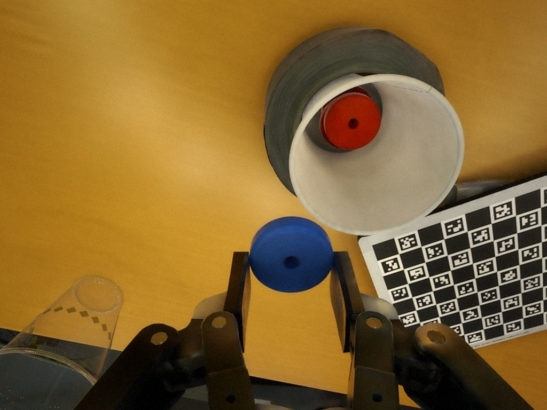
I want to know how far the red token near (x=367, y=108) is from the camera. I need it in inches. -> 9.3 inches
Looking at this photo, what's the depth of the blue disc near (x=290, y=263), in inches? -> 6.5 inches
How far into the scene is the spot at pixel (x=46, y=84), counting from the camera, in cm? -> 27.6 centimeters
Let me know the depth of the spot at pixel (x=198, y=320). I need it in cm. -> 13.1 centimeters
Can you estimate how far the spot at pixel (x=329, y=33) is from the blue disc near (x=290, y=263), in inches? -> 6.4 inches
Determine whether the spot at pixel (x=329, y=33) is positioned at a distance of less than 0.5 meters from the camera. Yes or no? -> yes
